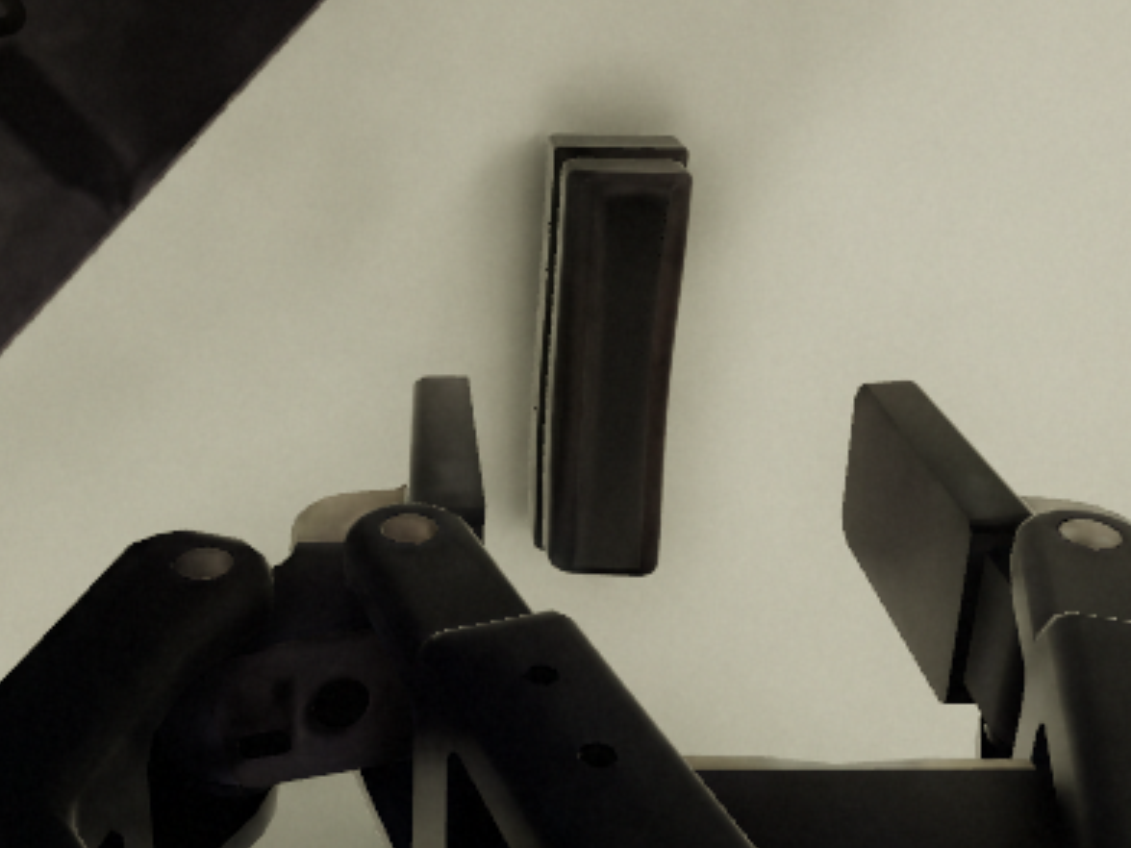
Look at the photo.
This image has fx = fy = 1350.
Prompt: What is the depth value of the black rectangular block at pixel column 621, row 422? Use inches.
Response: about 7.8 inches

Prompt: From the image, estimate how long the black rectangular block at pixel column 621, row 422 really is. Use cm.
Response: about 6.6 centimeters

